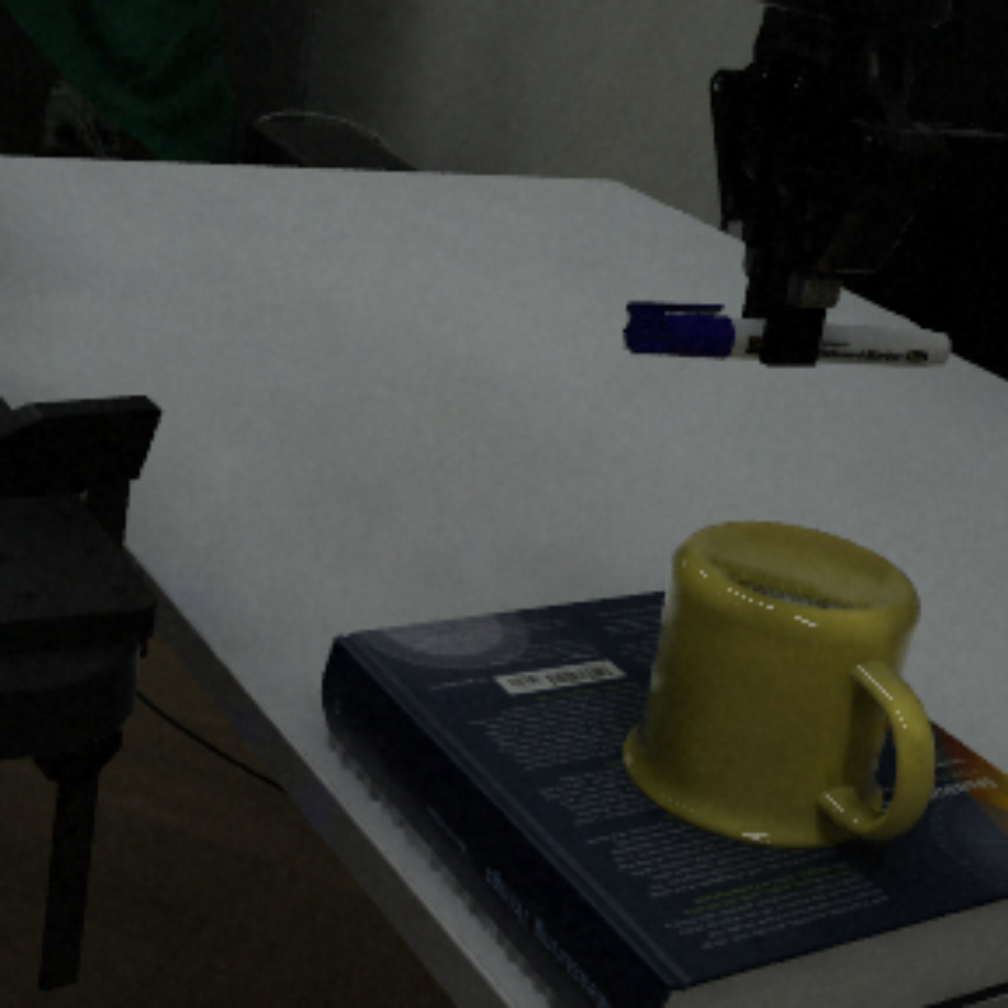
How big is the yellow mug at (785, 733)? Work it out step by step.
True span ≈ 11.9 cm
Opposite edges: (756, 846), (838, 535)
Span in the image = sqrt((838 - 756)^2 + (846 - 535)^2) = 322 px
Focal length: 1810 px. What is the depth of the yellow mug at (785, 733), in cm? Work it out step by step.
Distance from the camera = focal length * true span / span in the image = 1810 * 11.9 / 322 = 66.9 cm
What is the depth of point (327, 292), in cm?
131.9
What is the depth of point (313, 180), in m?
1.65
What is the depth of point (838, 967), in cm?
58.7
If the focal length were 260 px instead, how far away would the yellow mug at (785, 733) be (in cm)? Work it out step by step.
Distance from the camera = focal length * true span / span in the image = 260 * 11.9 / 322 = 9.6 cm
